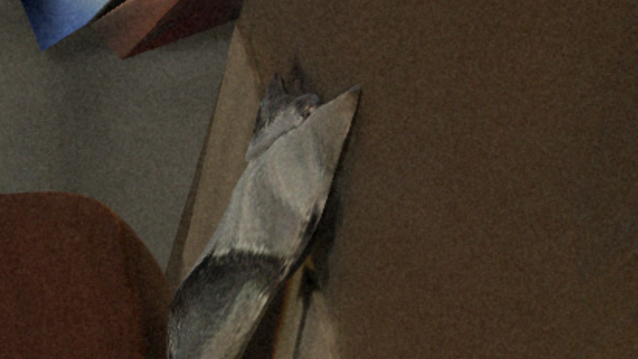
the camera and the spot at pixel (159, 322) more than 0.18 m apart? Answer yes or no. yes
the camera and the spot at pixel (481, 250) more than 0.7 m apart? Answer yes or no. no
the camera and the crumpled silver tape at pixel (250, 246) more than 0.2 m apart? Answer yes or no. yes
